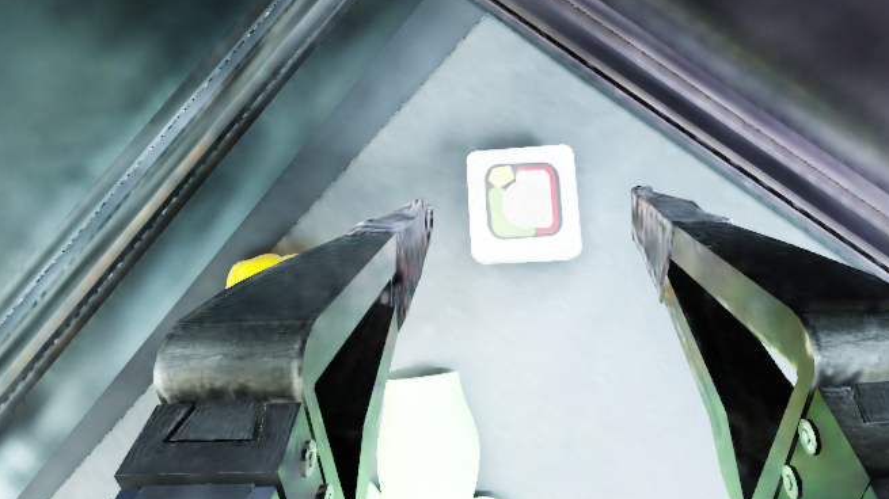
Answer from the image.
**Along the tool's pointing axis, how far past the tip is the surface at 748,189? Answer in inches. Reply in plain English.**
1.9 inches in the pointing direction.

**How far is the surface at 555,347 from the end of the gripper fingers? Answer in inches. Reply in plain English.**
Around 2.8 inches, I'd say.

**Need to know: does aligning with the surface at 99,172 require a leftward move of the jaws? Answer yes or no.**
yes

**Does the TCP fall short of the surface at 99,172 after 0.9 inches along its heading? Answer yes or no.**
yes

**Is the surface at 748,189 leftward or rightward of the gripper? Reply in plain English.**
I'd say right.

